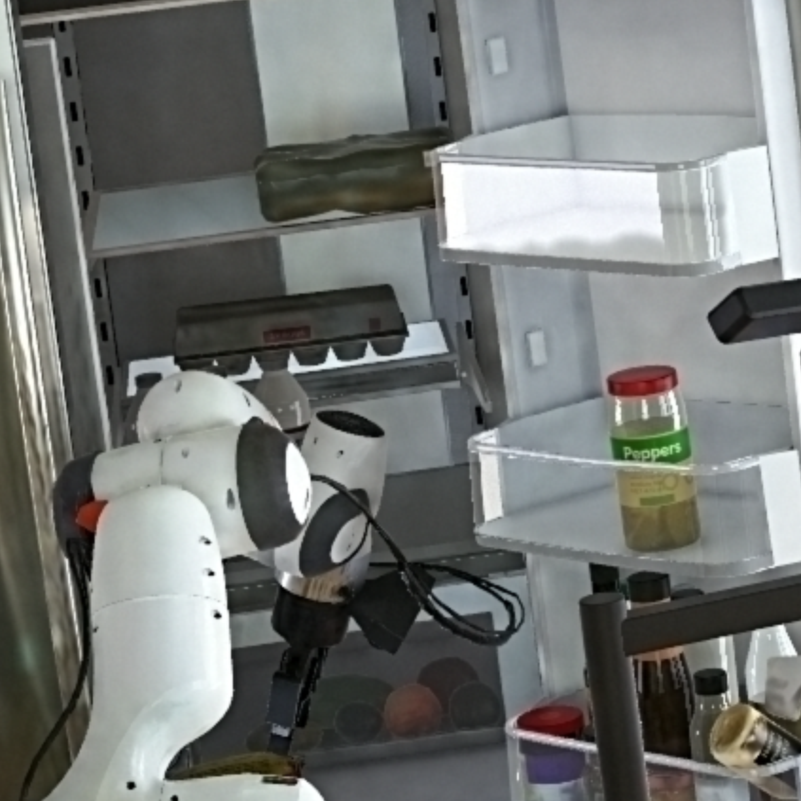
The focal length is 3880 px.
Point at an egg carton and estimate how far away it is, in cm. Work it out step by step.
Position in the image: (258, 328)
Edges: (172, 345), (405, 318)
Span in pixels = √((405 − 172)² + (345 − 318)²) = 235 px
Actual span ≈ 25.0 cm
Distance from the camera = focal length × actual span / span in pixels = 3880 × 25.0 / 235 = 412.8 cm
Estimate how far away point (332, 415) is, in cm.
369.0
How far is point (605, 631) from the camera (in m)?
2.809
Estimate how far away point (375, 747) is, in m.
4.005
